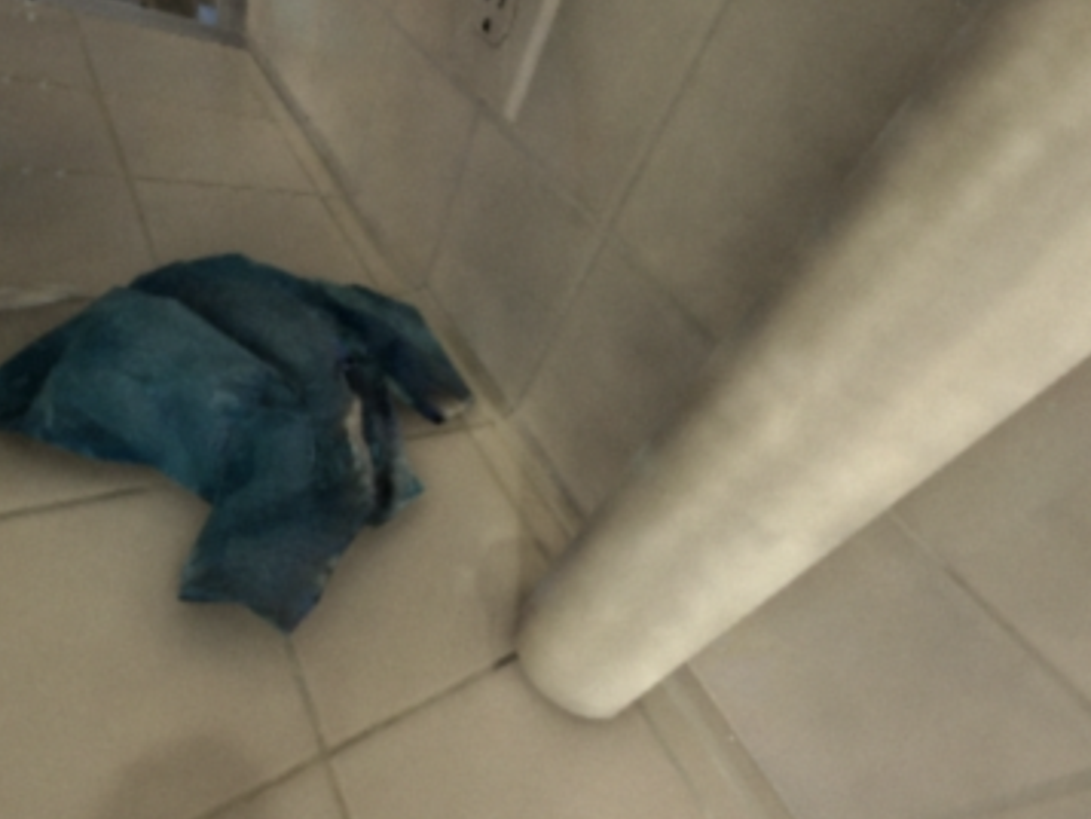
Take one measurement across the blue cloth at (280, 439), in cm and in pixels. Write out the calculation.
Real span ≈ 13.3 cm
Edges: (115, 287), (375, 526)
Span in the image = √((375 - 115)² + (526 - 287)²) = 353 px
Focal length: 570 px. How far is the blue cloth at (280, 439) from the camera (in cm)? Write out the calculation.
Distance from the camera = focal length × real span / span in the image = 570 × 13.3 / 353 = 21.5 cm
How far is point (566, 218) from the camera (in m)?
0.257
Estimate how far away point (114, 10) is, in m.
0.477
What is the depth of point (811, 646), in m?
0.196
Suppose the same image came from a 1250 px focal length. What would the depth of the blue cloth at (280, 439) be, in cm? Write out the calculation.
Distance from the camera = focal length × real span / span in the image = 1250 × 13.3 / 353 = 47.1 cm
